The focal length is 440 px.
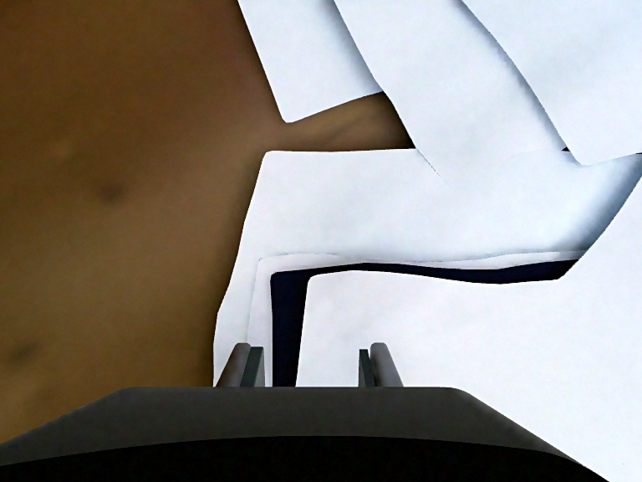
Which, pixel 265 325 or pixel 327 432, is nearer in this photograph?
pixel 327 432

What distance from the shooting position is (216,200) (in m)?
0.14

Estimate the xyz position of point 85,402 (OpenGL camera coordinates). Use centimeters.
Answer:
(-7.2, -5.0, -13.4)

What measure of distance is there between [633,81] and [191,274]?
0.16m

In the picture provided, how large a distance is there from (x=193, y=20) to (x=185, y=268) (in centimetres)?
7.7

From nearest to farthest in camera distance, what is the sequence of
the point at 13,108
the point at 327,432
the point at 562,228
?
the point at 327,432 → the point at 13,108 → the point at 562,228

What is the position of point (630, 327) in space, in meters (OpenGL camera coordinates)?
(0.104, -0.029, -0.147)

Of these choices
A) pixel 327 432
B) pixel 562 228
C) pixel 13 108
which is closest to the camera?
pixel 327 432

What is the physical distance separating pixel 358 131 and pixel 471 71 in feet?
0.14

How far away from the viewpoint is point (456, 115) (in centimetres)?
14.3

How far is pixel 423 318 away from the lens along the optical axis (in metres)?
0.14

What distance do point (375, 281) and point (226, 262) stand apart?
0.05m

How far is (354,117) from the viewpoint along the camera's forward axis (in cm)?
14.5

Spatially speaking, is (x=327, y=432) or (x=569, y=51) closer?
(x=327, y=432)

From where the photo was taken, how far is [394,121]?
5.80 inches

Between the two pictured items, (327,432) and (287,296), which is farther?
(287,296)

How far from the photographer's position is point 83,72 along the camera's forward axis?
0.13 m

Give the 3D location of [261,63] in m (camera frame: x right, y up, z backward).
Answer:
(-0.019, 0.056, -0.138)

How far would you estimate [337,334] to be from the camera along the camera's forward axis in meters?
0.13

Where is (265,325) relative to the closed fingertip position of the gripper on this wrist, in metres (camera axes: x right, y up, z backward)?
(-0.015, 0.010, -0.026)

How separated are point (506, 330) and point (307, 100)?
98 mm

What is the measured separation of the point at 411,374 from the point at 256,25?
0.12 metres

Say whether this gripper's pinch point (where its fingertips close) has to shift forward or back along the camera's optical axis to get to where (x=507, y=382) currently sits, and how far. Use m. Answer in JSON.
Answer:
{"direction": "forward", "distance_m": 0.032}

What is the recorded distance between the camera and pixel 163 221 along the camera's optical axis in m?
0.14

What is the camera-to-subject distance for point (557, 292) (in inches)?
5.62

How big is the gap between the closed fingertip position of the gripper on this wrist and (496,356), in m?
0.07

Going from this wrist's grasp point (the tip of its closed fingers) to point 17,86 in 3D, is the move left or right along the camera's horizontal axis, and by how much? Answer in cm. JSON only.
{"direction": "left", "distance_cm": 8.6}
